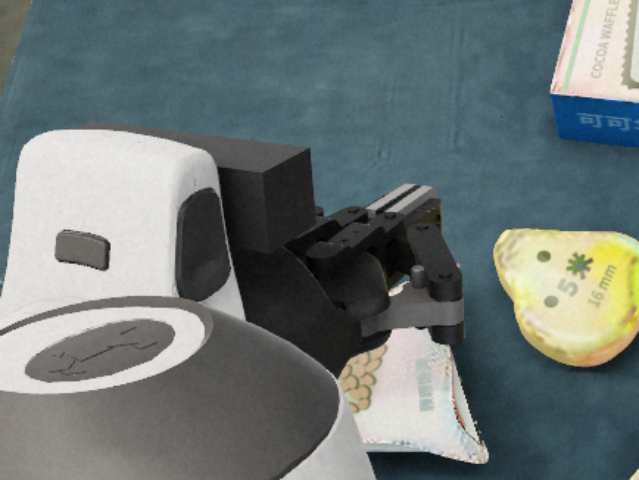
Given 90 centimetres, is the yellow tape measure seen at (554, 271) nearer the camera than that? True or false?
True
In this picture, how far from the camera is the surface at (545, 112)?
Approximately 71.6 centimetres
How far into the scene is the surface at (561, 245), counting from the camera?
Approximately 63.3 centimetres
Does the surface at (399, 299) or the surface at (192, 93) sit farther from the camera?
The surface at (192, 93)
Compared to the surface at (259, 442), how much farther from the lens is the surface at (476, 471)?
Approximately 40.8 centimetres
